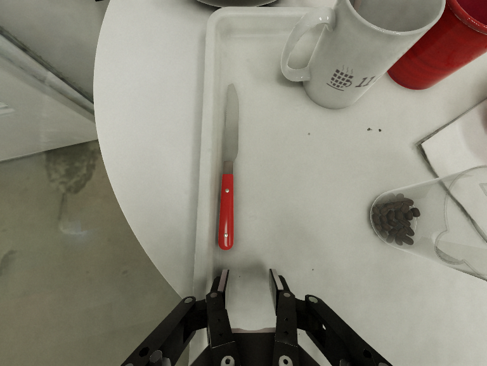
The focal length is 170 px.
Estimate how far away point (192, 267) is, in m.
0.195
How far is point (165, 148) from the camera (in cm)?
22.0
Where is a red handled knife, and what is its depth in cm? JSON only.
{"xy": [228, 164], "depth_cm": 20.2}
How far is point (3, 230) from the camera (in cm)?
90.5
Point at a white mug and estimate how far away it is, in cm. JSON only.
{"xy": [355, 37], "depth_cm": 14.0}
